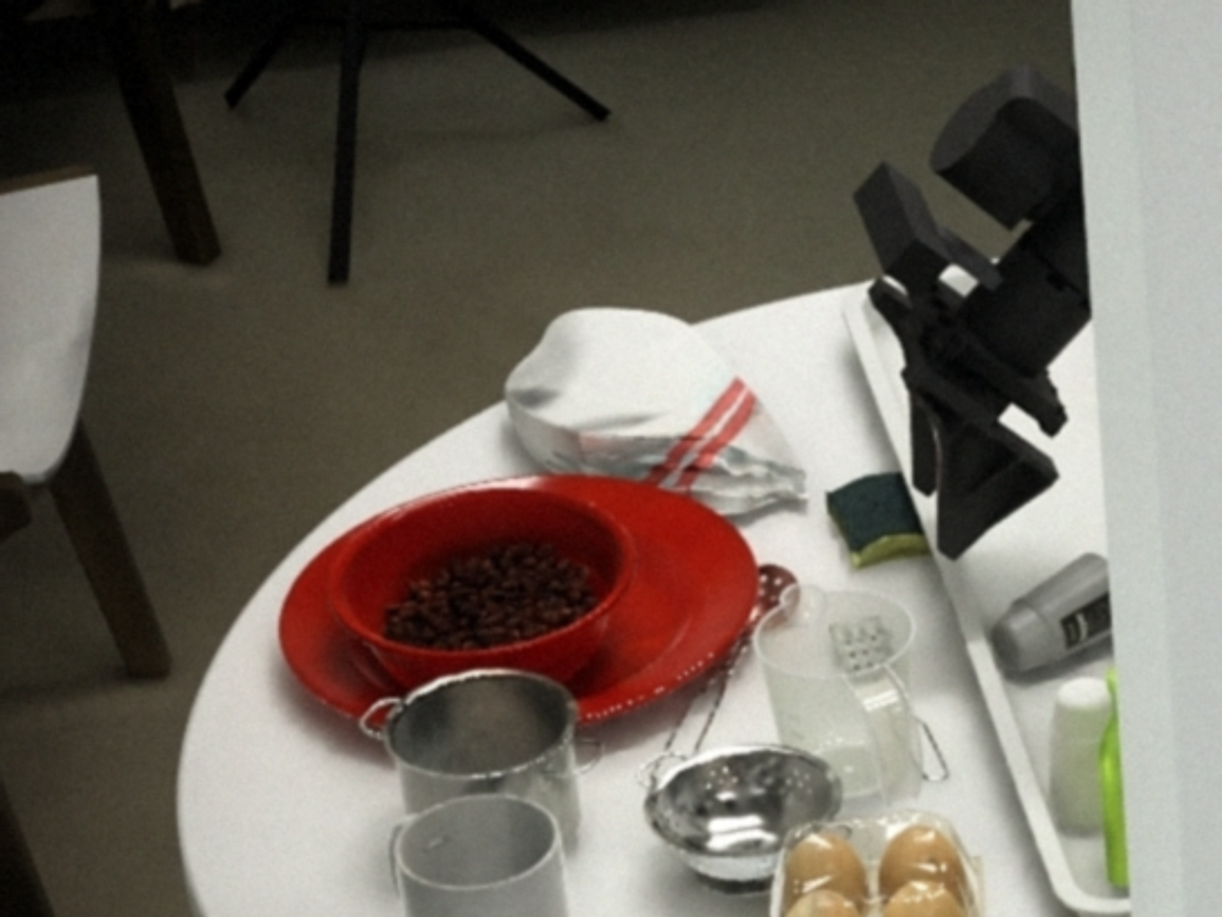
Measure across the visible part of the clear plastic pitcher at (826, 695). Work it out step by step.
Real size ≈ 7.3 cm
Edge pixels: (768, 699), (911, 691)
Apparent size = √((911 - 768)² + (699 - 691)²) = 143 px
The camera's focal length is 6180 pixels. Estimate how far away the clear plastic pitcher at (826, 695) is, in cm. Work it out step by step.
Distance from the camera = focal length × real size / apparent size = 6180 × 7.3 / 143 = 315.5 cm
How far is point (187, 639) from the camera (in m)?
4.699
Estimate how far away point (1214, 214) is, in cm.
147.3
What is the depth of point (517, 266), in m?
5.158
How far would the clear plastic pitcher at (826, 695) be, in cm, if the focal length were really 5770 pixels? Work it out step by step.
Distance from the camera = focal length × real size / apparent size = 5770 × 7.3 / 143 = 294.6 cm
